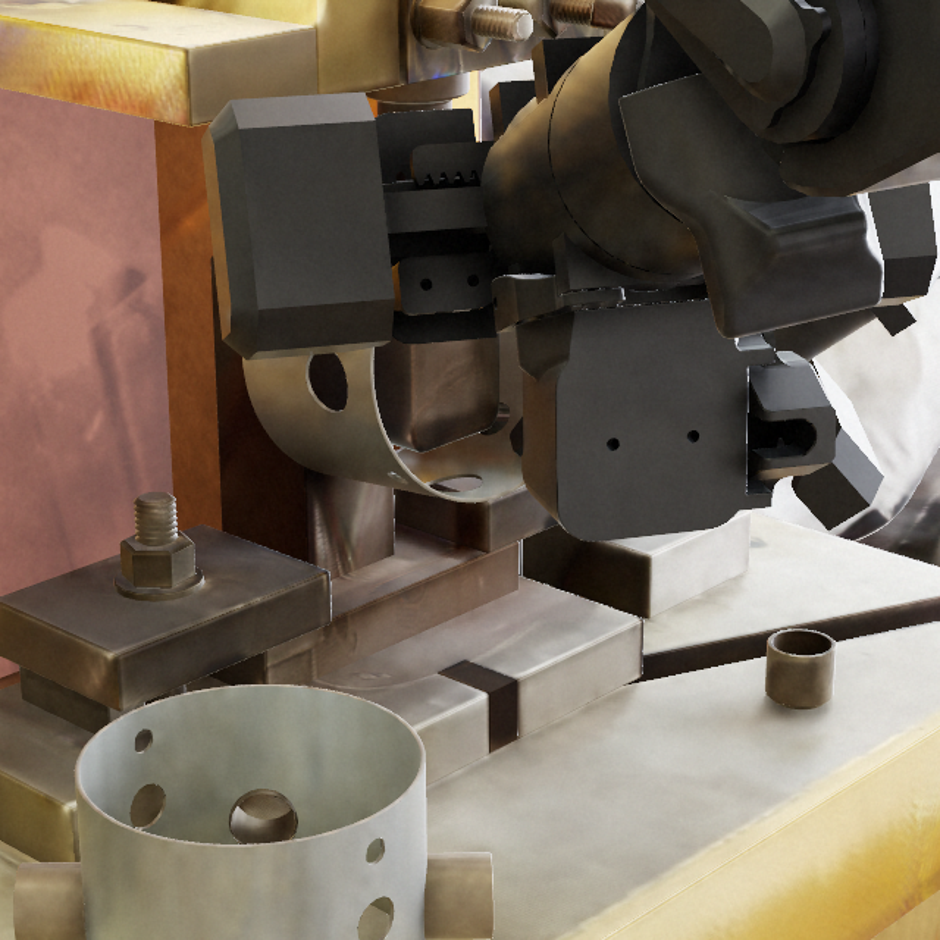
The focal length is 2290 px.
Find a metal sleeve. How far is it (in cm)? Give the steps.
Location: (790, 683)
Edge pixels: (765, 667), (833, 671)
Apparent size = sqrt((833 - 765)**2 + (671 - 667)**2) = 68 px
Physical size ~ 2.6 cm
Distance = focal length * physical size / apparent size = 2290 * 2.6 / 68 = 87.6 cm
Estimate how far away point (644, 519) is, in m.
0.548
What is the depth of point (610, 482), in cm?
54.3
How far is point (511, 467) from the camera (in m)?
0.829
